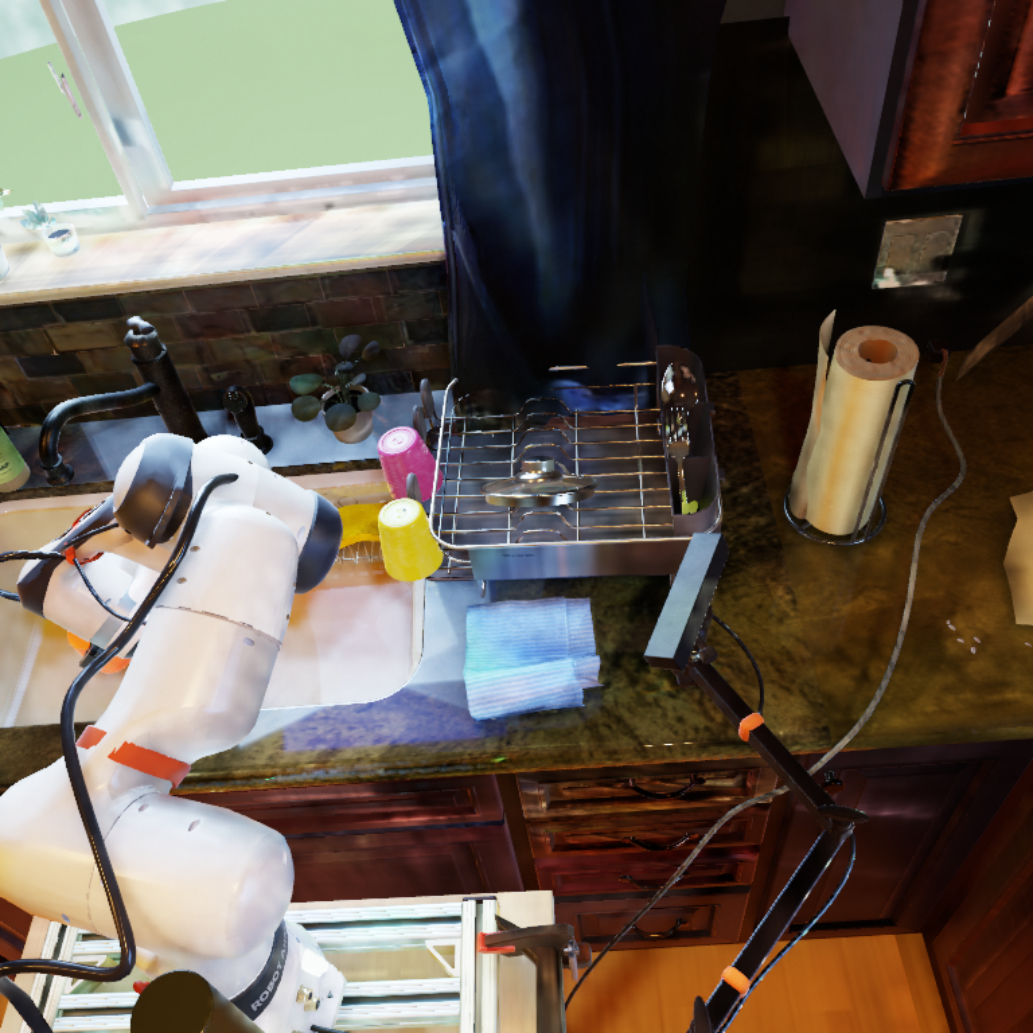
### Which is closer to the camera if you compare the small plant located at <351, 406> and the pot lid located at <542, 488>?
the pot lid

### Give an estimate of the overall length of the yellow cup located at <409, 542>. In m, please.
approx. 0.11 m

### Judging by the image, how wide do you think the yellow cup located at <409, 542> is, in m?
approx. 0.06 m

